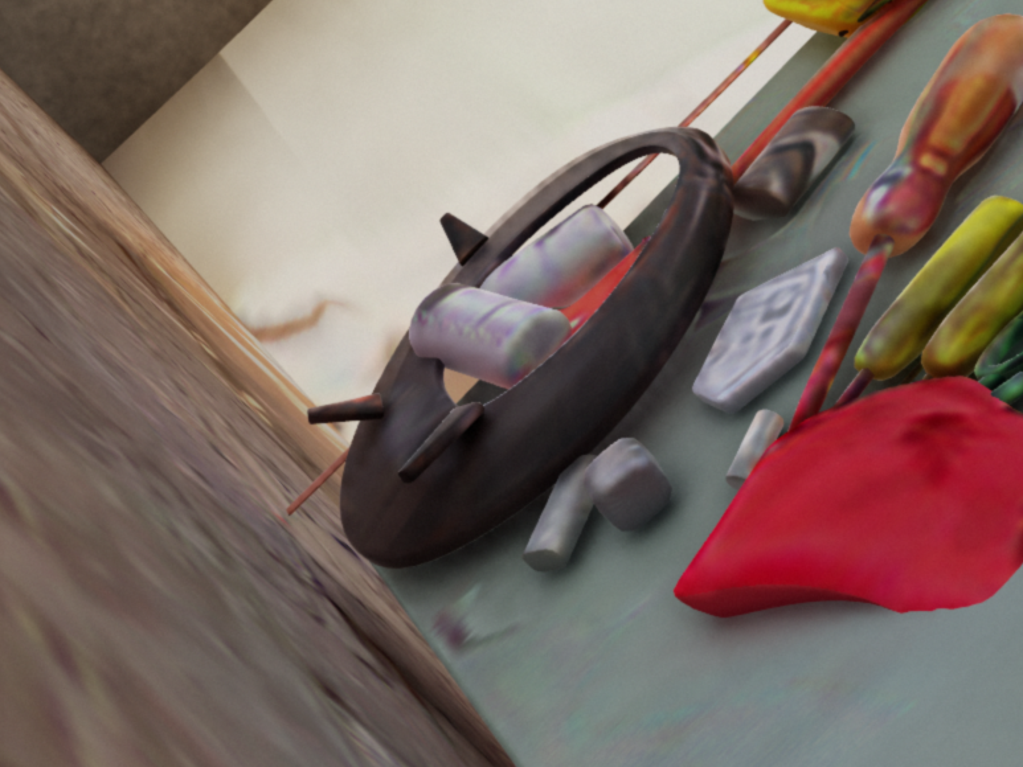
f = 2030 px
Input: From the dark oval ring at pixel x=465, y=487, how far is the small metal block at pixel x=614, y=476? I need it in m.
Output: Close to 0.092 m.
Input: In terms of distance to the camera, which is greater: the green scissors at pixel x=1003, y=378 or the dark oval ring at pixel x=465, y=487?
Output: That would be the dark oval ring.
Input: What width must the gripper clear to close on the small metal block at pixel x=614, y=476? I need it in m.
Output: Best guess: 0.027 m.
Input: What's the depth of the small metal block at pixel x=614, y=476 in this frame? I need it in m.
Output: Roughly 0.722 m.
